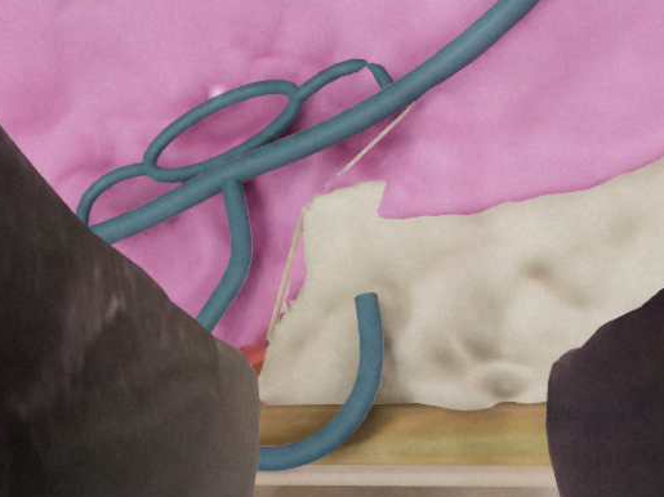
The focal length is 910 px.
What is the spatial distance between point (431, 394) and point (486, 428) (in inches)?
0.62

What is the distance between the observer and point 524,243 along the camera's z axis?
229 millimetres

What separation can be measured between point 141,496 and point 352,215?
179 mm

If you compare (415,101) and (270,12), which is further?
(270,12)

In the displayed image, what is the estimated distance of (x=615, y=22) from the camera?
0.224 m

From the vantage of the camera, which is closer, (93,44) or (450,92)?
(450,92)

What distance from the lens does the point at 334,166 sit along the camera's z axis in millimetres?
250

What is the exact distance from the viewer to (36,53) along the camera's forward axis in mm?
291

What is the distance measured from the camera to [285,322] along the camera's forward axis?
261 mm

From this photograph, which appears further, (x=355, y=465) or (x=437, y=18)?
(x=437, y=18)

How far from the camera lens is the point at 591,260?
0.728 feet

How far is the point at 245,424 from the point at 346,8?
179 millimetres

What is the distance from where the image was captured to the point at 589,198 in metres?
0.220

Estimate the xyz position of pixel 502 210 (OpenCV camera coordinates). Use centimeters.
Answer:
(4.3, -1.0, 23.1)

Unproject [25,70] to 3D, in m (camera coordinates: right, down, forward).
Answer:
(-0.098, -0.057, 0.295)

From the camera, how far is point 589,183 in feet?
0.715

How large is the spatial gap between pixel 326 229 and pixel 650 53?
0.092 meters
